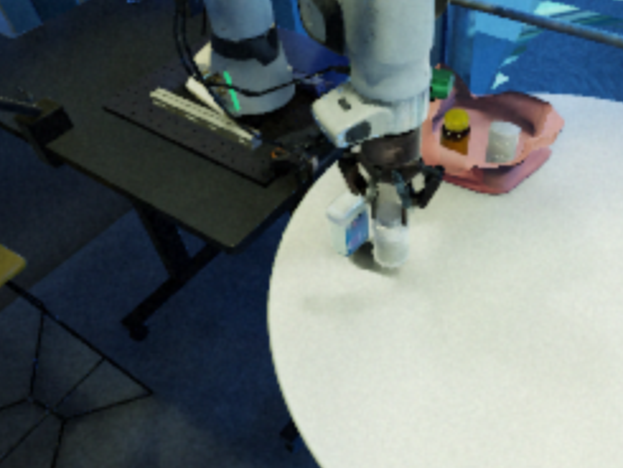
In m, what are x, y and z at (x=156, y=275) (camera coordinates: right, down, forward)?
(-0.602, 0.171, 2.365)

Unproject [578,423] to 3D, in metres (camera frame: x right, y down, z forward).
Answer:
(0.334, 0.236, 0.674)

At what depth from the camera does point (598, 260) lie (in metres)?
0.829

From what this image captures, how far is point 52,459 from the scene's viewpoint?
6.223 ft

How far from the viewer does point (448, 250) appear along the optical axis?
0.878 meters

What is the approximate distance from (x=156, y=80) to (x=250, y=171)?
397 mm

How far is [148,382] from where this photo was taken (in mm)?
2035

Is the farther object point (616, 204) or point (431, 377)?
point (616, 204)

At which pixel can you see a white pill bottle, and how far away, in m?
(397, 240), 0.797 m

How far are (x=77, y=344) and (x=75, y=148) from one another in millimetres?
1220

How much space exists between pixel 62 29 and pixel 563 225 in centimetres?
130.4

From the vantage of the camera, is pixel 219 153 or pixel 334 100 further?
pixel 219 153

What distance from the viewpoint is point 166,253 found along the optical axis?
204.4 centimetres

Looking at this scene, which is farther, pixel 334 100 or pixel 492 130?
pixel 492 130

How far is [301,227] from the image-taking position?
94.7cm

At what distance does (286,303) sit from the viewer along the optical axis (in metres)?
0.851

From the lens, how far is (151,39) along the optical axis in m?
1.448

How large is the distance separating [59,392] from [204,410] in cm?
52.6
